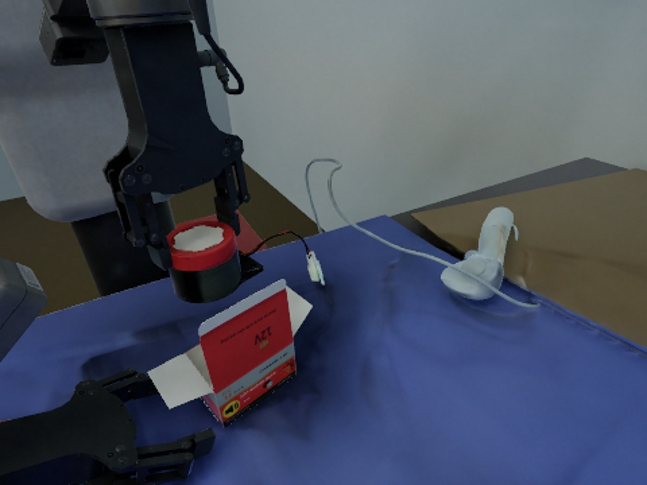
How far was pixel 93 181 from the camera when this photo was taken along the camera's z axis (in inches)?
17.35

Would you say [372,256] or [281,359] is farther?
[372,256]

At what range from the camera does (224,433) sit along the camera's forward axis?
1.077ft

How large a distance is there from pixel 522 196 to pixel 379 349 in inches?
16.44

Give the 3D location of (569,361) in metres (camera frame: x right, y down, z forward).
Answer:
(0.231, 0.113, 0.387)

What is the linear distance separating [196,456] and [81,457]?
0.254 ft

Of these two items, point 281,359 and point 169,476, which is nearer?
point 169,476

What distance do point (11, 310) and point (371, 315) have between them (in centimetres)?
33.3

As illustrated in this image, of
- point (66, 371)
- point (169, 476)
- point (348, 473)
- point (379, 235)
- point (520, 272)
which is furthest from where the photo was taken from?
point (379, 235)

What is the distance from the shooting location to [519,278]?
475 millimetres

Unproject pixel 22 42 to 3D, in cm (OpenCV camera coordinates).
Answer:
(-26.8, -17.8, 34.4)

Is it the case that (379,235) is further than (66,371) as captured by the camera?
Yes

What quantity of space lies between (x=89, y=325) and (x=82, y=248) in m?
0.127

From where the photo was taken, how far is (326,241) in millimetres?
581

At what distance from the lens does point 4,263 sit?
20.0cm

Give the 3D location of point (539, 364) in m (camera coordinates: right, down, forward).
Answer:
(0.203, 0.115, 0.385)

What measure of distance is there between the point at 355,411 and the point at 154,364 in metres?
0.203

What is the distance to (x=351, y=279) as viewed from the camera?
0.502 metres

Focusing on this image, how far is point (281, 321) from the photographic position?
1.093 feet

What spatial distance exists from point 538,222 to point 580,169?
309 millimetres

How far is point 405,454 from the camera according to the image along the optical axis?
313 mm

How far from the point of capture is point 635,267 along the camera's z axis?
0.494 meters

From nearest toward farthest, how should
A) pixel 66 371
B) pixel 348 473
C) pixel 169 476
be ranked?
pixel 169 476, pixel 348 473, pixel 66 371
